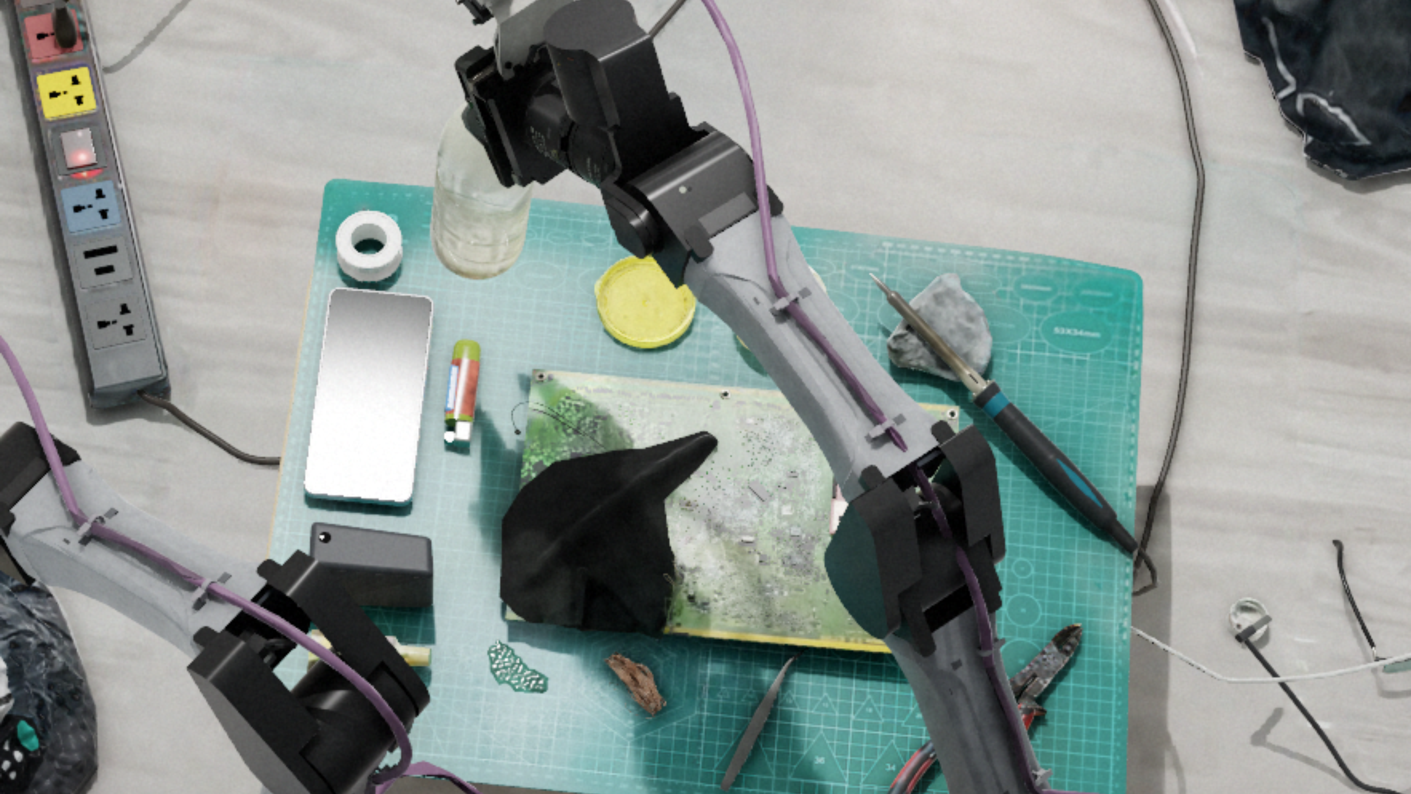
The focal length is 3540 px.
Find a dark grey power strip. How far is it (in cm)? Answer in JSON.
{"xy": [79, 154], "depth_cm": 276.8}
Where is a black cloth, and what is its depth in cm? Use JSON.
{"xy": [558, 532], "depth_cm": 243.0}
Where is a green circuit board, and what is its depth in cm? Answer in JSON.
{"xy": [731, 518], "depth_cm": 244.6}
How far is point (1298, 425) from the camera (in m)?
2.82
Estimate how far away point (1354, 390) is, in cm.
283.4
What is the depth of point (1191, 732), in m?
2.70
